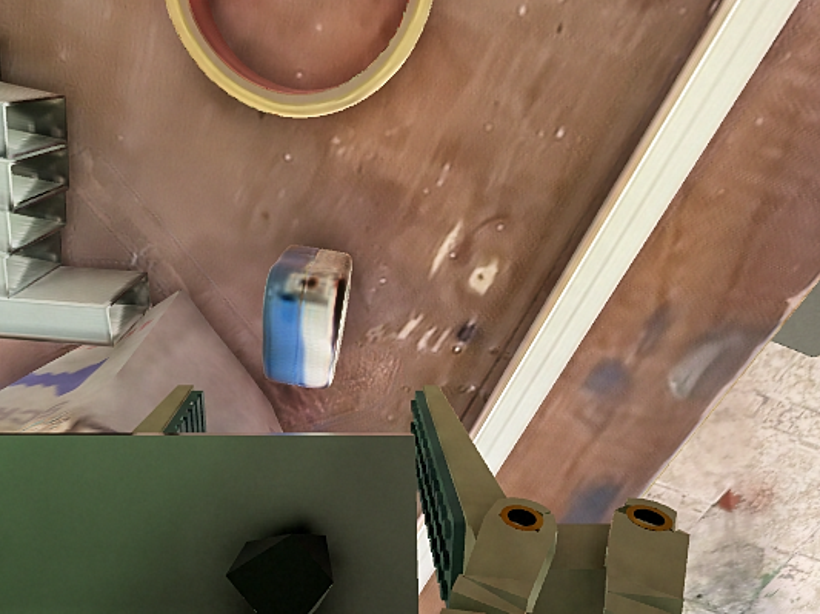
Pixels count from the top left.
* **jaw alignment to the masking tape roll near (251, 90):** left 1.0 inches, up 3.6 inches
* **hand-cam up/down offset from the tool axis to the small blue-white block near (302, 279):** up 1.0 inches
* **fingertip-to-long white strip near (743, 34) displacement:** right 5.8 inches, up 4.3 inches, forward 2.9 inches
* **up/down move to align with point (37, 66) (tool frame):** up 4.1 inches
